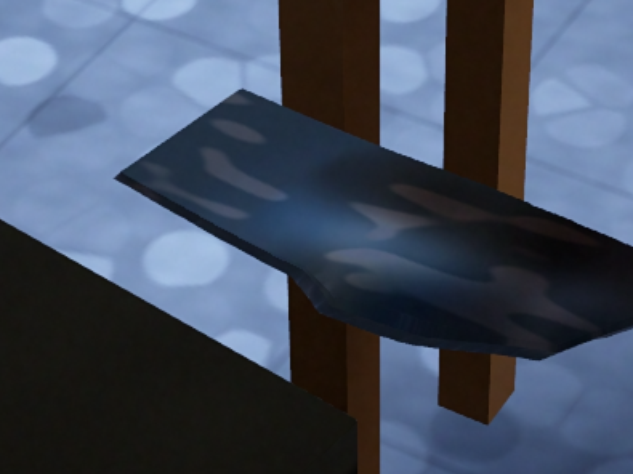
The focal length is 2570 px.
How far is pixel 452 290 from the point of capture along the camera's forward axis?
1.531m

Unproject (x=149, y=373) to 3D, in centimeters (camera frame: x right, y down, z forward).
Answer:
(-10.4, 8.6, 160.5)

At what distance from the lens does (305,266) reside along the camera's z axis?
5.147 feet

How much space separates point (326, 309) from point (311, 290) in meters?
0.019

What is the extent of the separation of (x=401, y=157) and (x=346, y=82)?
15.5cm

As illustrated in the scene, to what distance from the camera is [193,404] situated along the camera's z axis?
158.4cm

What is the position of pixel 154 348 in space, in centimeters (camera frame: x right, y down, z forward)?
(-10.2, 7.0, 162.2)

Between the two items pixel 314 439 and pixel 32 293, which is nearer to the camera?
pixel 314 439

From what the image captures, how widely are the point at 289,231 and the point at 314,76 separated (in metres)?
0.187

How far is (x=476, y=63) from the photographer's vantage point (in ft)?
6.547

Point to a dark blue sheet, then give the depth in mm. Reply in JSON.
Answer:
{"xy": [540, 265], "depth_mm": 1530}

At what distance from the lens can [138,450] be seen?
1.556 m

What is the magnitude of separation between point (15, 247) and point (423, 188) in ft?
0.961

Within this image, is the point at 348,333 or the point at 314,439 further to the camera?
the point at 348,333

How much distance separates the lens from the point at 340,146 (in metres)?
1.609

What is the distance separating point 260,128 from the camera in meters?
1.629

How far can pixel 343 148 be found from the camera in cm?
160.8
